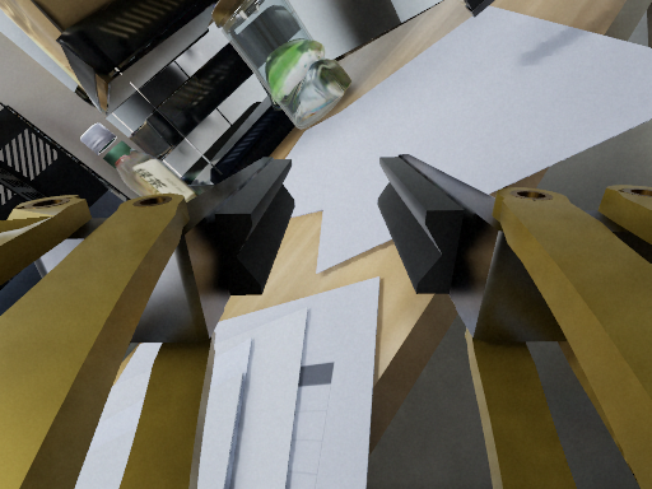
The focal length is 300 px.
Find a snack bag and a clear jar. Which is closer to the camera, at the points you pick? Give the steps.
Snack bag: pixel (334, 78), depth ≈ 45.0 cm
Clear jar: pixel (259, 28), depth ≈ 39.4 cm
Depths: 39.4 < 45.0
Closer to the camera: clear jar
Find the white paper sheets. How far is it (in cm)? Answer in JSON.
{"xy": [270, 348], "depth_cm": 18.4}
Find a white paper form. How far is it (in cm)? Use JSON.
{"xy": [324, 428], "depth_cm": 13.1}
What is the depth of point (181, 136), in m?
0.447
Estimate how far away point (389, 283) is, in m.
0.165
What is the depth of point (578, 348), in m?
0.023
